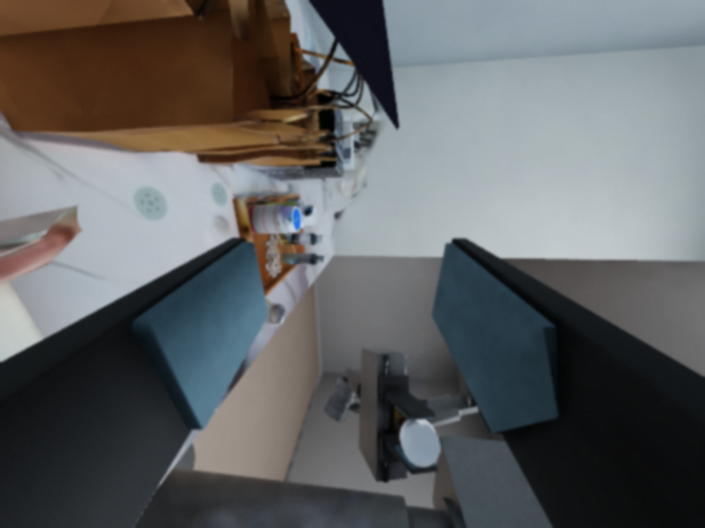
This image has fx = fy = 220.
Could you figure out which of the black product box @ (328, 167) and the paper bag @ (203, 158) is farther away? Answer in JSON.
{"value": "black product box"}

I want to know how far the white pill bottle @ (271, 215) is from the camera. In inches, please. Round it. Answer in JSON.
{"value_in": 15}

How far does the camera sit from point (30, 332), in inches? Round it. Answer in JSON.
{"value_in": 4}

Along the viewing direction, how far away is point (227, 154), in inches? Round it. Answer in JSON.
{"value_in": 11}

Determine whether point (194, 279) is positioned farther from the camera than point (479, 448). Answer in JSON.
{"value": false}

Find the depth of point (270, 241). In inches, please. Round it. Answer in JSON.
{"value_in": 19}

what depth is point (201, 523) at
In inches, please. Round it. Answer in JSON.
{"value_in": 12}

